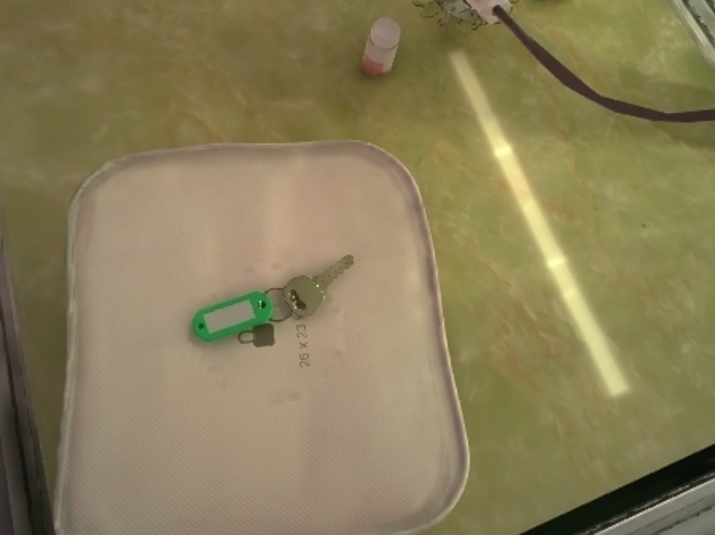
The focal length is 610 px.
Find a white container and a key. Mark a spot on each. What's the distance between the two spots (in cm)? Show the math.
White container: pixel (210, 449), depth ≈ 34.9 cm
Key: pixel (210, 317), depth ≈ 37.5 cm
Offset in the image plane ≈ 7.2 cm
Depth offset = 37.5 − 34.9 = 2.6 cm
Total distance = √(offset in the image plane² + depth offset²) = √(7.2² + 2.6²) = 7.7 cm
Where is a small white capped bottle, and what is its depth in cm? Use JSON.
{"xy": [375, 61], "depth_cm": 56.3}
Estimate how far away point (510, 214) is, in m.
0.546
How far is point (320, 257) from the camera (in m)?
0.405
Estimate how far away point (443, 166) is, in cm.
55.6
